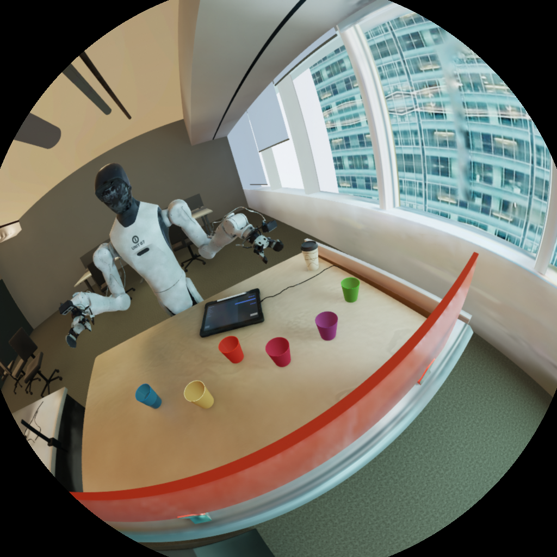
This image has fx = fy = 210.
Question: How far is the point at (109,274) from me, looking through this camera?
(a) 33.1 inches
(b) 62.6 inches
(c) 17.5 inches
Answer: a

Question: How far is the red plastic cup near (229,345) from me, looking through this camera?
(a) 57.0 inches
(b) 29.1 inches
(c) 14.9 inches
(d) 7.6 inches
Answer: b

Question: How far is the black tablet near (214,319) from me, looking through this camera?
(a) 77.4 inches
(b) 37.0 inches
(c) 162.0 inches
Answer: b

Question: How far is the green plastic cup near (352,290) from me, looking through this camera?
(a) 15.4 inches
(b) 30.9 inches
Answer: b

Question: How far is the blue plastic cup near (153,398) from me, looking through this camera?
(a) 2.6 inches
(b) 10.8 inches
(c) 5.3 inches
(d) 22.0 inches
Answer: d

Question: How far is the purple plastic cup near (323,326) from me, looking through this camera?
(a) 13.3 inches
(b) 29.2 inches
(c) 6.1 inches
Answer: b

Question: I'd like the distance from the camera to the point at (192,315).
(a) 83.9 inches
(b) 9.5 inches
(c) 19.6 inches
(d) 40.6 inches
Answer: d

